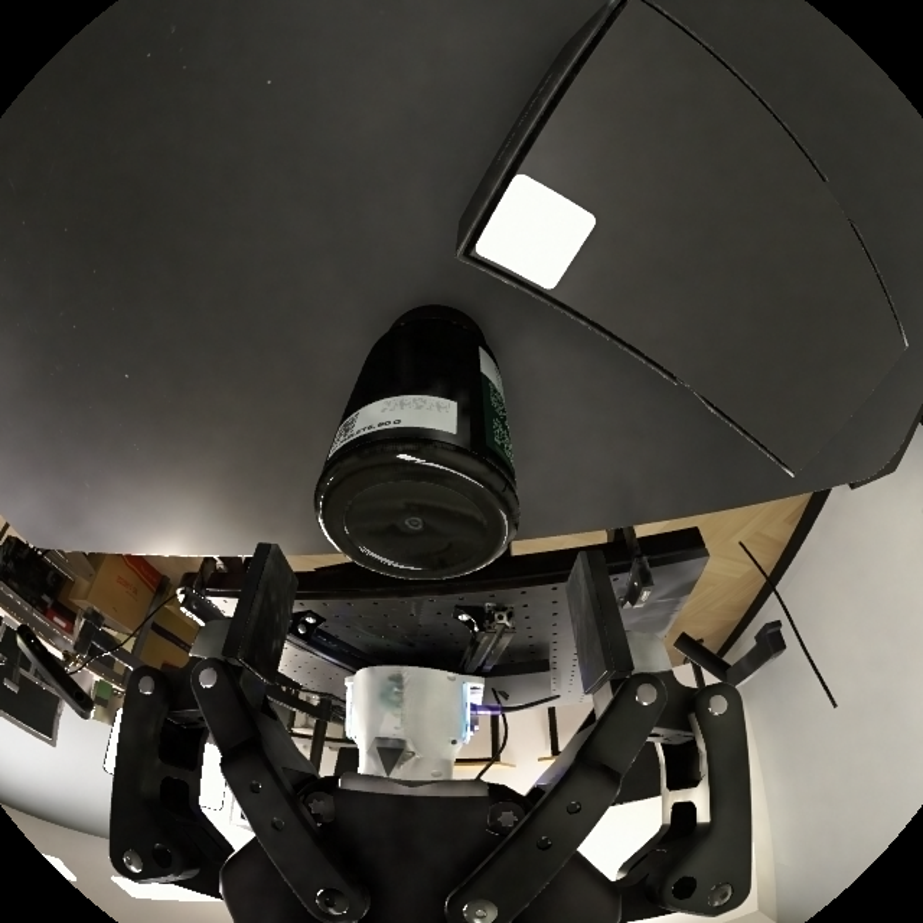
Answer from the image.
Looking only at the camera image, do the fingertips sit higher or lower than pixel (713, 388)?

lower

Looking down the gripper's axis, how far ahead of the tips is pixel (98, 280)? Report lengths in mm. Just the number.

113

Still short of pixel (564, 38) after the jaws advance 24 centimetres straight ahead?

no

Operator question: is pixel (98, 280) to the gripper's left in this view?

yes

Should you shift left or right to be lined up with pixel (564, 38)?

right

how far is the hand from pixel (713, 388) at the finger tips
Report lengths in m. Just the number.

0.115

